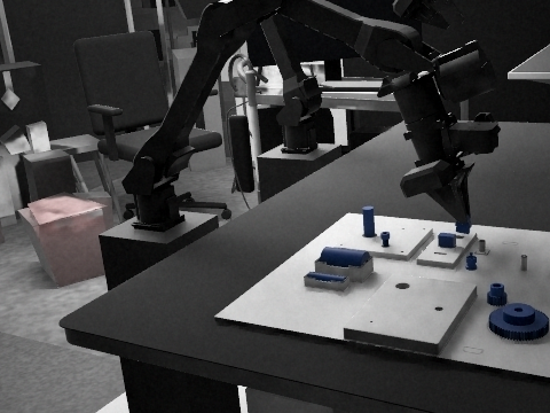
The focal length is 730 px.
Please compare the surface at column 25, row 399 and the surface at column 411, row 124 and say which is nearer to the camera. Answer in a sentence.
The surface at column 25, row 399 and the surface at column 411, row 124 differ in depth, and the closer of them is the surface at column 411, row 124.

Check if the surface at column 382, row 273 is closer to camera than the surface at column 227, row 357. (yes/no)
No.

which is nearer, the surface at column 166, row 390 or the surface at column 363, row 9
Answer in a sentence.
Of the surface at column 166, row 390 and the surface at column 363, row 9, the camera is closer to the surface at column 166, row 390.

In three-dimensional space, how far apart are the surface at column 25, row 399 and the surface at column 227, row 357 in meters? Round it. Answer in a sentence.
The distance separating the surface at column 25, row 399 and the surface at column 227, row 357 is roughly 1.9 m.

